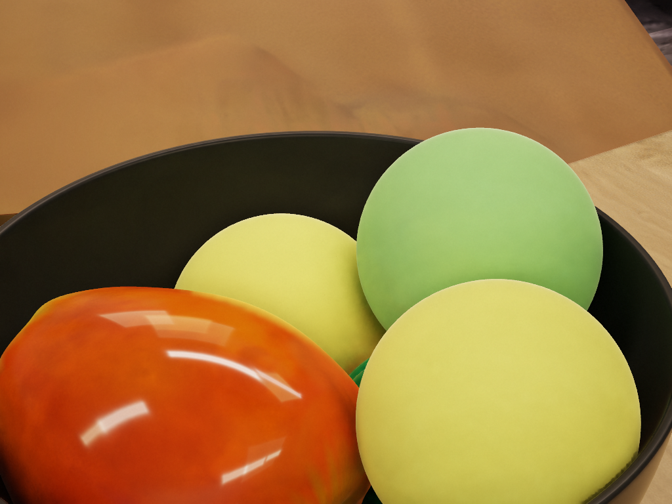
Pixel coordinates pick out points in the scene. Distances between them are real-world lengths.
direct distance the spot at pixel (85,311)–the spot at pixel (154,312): 17 mm
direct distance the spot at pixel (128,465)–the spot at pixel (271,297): 75 mm
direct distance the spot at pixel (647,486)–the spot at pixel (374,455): 58 mm
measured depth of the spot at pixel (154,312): 301 mm
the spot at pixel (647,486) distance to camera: 293 mm
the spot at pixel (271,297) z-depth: 344 mm
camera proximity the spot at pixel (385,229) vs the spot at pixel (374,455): the spot at pixel (374,455)
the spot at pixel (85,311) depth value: 308 mm
